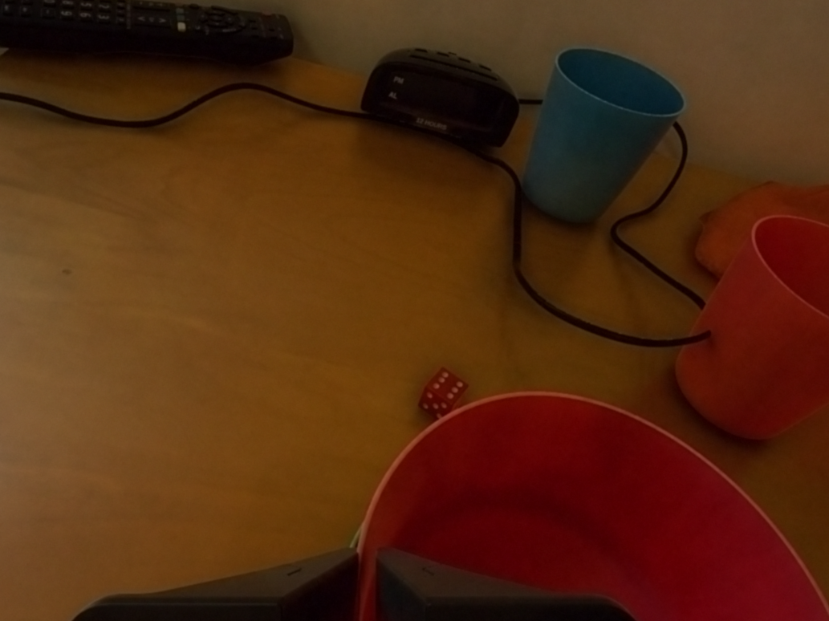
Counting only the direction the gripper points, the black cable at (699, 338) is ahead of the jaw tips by 13cm.
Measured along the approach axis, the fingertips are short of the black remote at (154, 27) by 27cm.
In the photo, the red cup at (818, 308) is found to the right of the gripper.
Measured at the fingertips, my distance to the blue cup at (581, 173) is 28cm.
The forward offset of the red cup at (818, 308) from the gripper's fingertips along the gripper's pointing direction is 16cm.
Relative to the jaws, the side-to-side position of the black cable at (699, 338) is 14cm right.
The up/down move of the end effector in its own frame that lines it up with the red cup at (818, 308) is 5cm up.
